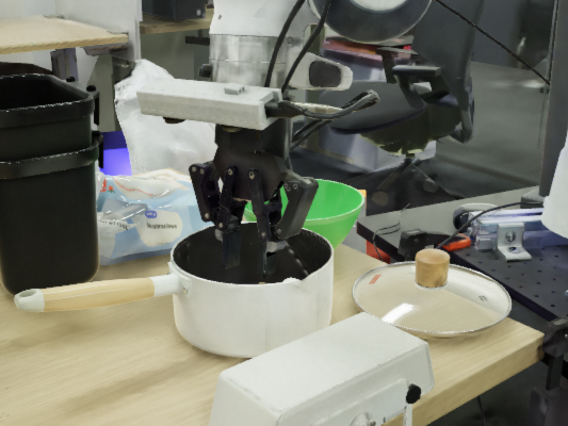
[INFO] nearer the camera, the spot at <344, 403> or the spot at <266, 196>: The spot at <344, 403>
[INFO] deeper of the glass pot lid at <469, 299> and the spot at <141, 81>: The spot at <141, 81>
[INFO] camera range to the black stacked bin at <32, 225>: 81 cm
